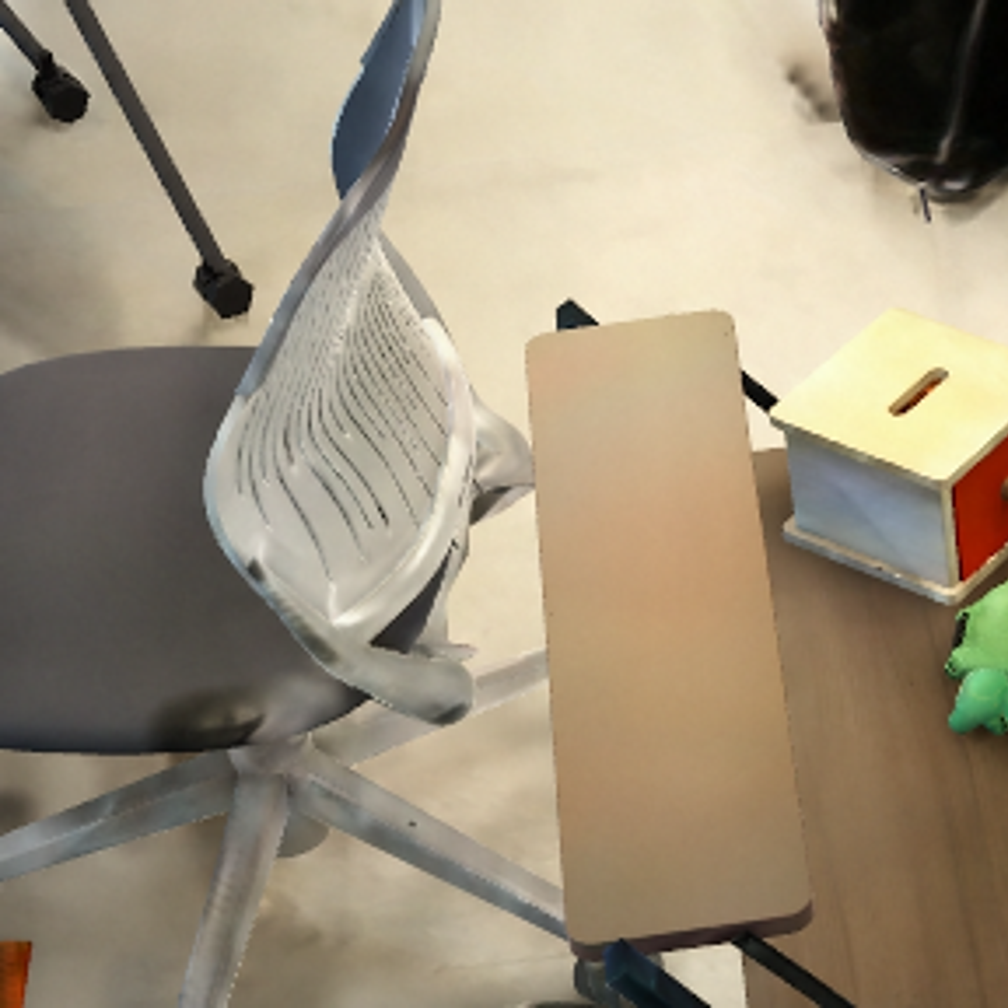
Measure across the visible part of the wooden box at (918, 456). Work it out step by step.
True span ≈ 18.3 cm
Edges: (872, 576), (966, 332)
Span in the image = √((966 − 872)² + (576 − 332)²) = 261 px
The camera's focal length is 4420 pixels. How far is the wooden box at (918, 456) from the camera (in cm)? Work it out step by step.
Depth = focal length × true span / span in the image = 4420 × 18.3 / 261 = 309.9 cm
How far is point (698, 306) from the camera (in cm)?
456.0
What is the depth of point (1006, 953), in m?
2.743
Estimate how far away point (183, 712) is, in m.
3.421
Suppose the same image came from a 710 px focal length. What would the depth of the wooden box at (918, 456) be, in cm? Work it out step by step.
Depth = focal length × true span / span in the image = 710 × 18.3 / 261 = 49.8 cm
